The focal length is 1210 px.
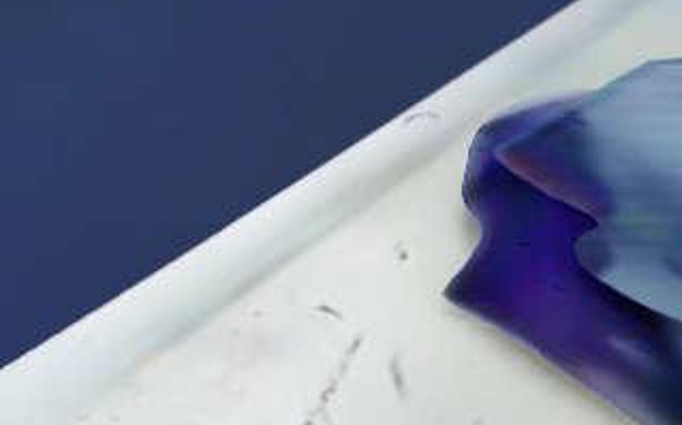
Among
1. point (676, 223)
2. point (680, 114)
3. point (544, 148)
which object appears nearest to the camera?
point (676, 223)

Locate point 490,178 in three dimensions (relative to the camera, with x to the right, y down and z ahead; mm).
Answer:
(58, -13, 470)

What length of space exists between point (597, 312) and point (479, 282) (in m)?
0.052

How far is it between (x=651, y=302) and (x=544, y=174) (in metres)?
0.073

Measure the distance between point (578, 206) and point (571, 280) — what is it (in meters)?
0.028

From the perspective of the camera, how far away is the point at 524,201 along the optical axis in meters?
0.442

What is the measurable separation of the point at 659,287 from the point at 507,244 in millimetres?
70

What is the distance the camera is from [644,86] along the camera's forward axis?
498 millimetres

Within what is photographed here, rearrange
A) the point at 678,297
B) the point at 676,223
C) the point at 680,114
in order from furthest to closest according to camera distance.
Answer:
the point at 680,114
the point at 676,223
the point at 678,297

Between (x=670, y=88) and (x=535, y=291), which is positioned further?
(x=670, y=88)

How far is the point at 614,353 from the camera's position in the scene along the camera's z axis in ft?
1.324

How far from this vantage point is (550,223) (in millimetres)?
423

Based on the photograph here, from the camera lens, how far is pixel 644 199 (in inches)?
16.90

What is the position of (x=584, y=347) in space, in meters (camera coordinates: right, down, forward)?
(0.082, 0.045, 0.409)

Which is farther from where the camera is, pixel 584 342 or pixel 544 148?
pixel 544 148

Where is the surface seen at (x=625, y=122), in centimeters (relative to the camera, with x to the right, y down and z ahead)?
(11.1, -3.5, 47.4)

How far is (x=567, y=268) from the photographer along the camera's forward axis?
0.412 meters

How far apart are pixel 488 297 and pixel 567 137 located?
0.235 feet

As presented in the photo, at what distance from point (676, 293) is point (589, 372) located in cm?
4.2

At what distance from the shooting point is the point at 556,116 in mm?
473

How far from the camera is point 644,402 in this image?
1.304 ft

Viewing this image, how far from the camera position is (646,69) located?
51.0 cm
